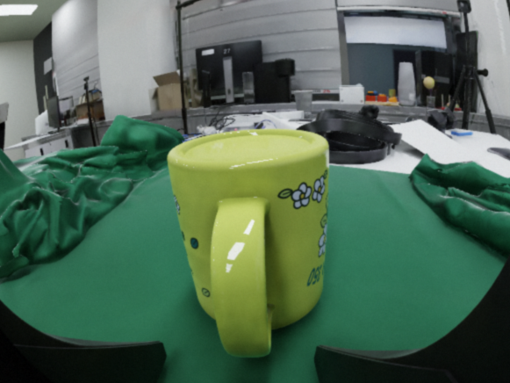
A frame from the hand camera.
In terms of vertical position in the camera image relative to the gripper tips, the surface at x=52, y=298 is further up.
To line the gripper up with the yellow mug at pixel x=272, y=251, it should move 0.015 m right and 0.052 m up.
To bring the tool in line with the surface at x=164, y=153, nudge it left.
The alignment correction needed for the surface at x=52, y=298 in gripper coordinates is 0.149 m left and 0.014 m down.
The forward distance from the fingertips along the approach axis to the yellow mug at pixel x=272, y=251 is 0.013 m.
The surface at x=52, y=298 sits 0.137 m from the camera.
